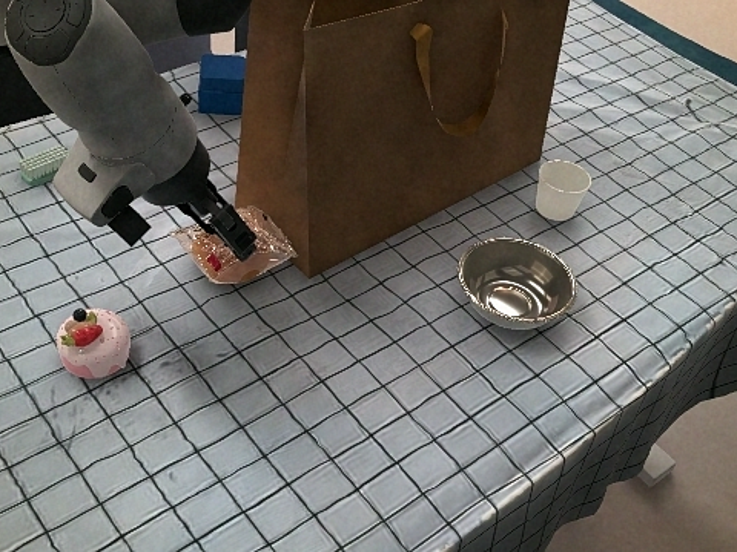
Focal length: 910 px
Operator: How far away from the viewer does the pink cake toy at column 102, row 344 sit?
Robot: The camera depth at the pink cake toy at column 102, row 344 is 853 mm.
Operator: Camera distance of the white cup at column 565, row 175?
Robot: From the viewpoint of this photo, the white cup at column 565, row 175 is 1134 mm away.
Operator: I'd like the distance from the camera to the point at column 317, row 183.
Robot: The estimated depth of the point at column 317, row 183 from the camera is 929 mm.
Operator: What distance is the point at column 415, row 177 from the camera at?
Robot: In camera coordinates, the point at column 415, row 177 has a depth of 1037 mm.
Operator: Figure out the depth difference between the point at column 246, row 158 and the closer point at column 134, row 121
Robot: With the point at column 134, row 121 set to zero depth, the point at column 246, row 158 sits at 277 mm.
